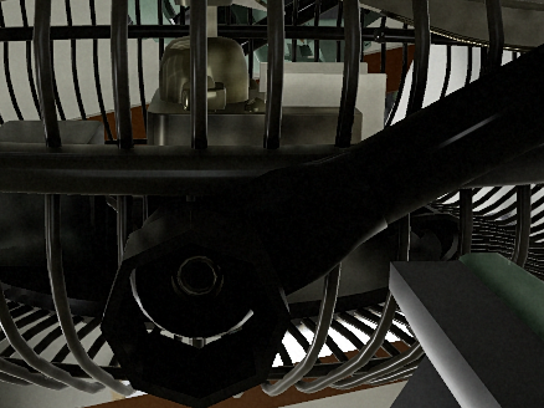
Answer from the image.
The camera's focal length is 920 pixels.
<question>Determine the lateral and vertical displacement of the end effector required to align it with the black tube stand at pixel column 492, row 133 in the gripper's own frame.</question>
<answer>Right: 3.7 centimeters; up: 2.2 centimeters</answer>
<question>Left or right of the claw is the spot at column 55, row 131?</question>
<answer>Left</answer>
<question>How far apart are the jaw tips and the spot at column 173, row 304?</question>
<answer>About 2.1 centimeters</answer>
